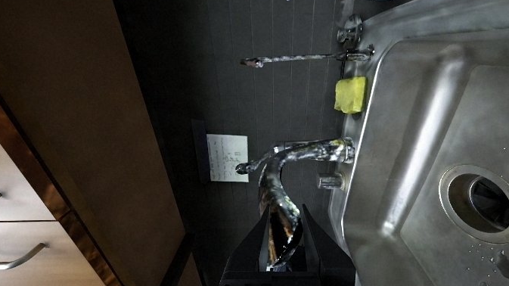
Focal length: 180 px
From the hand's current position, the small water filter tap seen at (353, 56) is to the right.
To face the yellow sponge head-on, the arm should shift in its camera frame up.
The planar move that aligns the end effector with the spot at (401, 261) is 28 centimetres to the right and 25 centimetres down.
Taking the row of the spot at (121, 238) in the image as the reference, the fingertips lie above it.
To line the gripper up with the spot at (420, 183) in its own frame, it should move 30 centimetres to the right and 6 centimetres down.
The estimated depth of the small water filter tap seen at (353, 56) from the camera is 33 centimetres.
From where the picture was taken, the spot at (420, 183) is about 38 centimetres away.
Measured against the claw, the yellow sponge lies right.
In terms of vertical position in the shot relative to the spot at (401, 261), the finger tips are further up.
